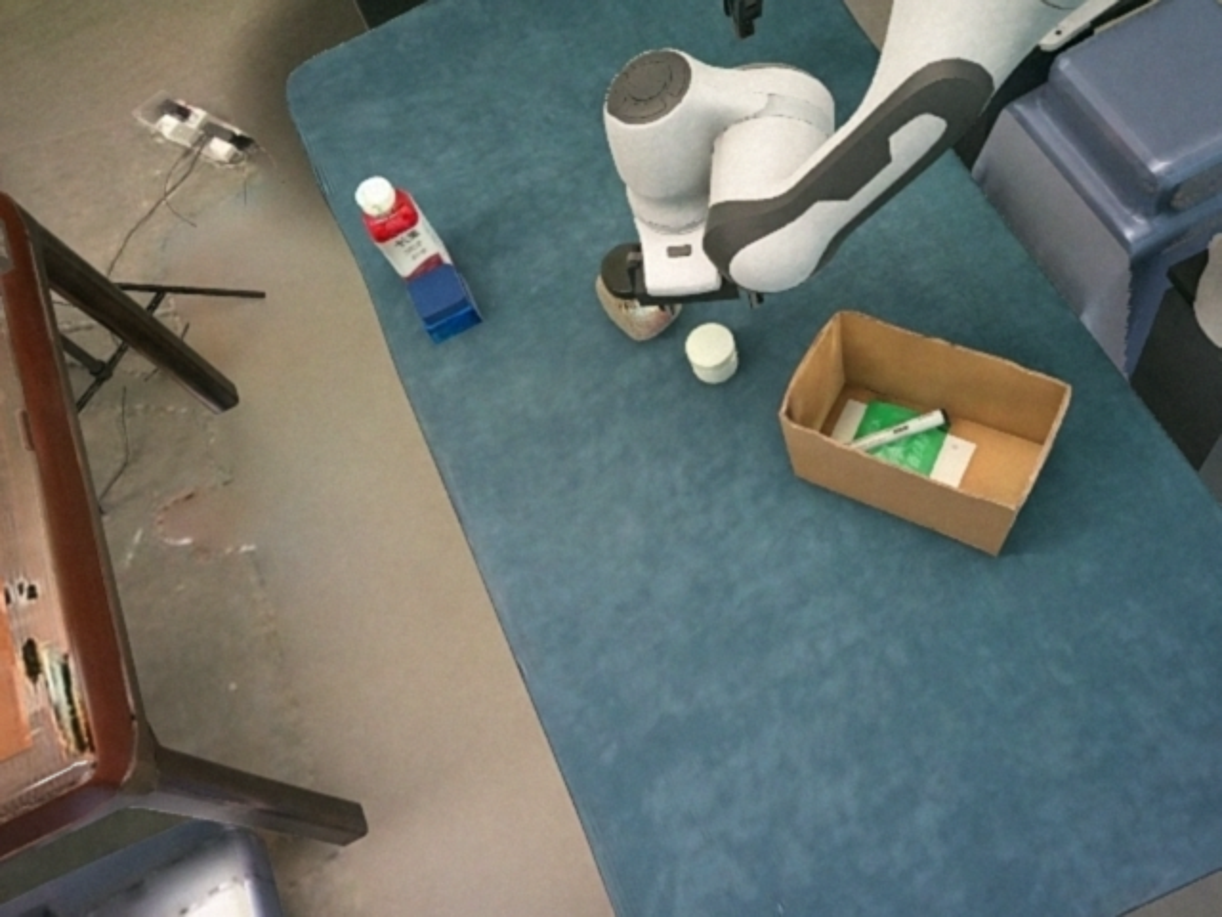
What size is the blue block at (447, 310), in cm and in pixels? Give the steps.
True span ≈ 8.4 cm
Opposite edges: (428, 271), (459, 334)
Span in the image = √((459 − 428)² + (334 − 271)²) = 70 px
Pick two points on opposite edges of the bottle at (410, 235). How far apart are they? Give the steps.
True span ≈ 6.5 cm
Opposite edges: (384, 254), (429, 223)
Span in the image = √((429 − 384)² + (254 − 223)²) = 55 px
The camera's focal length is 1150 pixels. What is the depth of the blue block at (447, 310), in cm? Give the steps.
Depth = focal length × true span ÷ span in the image = 1150 × 8.4 ÷ 70 = 138.0 cm
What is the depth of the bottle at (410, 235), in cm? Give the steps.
Depth = focal length × true span ÷ span in the image = 1150 × 6.5 ÷ 55 = 135.9 cm
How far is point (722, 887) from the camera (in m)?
1.103
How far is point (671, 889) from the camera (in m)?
1.112
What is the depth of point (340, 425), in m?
2.314
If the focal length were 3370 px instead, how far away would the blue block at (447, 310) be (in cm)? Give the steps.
Depth = focal length × true span ÷ span in the image = 3370 × 8.4 ÷ 70 = 404.4 cm
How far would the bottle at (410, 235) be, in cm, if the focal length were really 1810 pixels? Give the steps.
Depth = focal length × true span ÷ span in the image = 1810 × 6.5 ÷ 55 = 213.9 cm
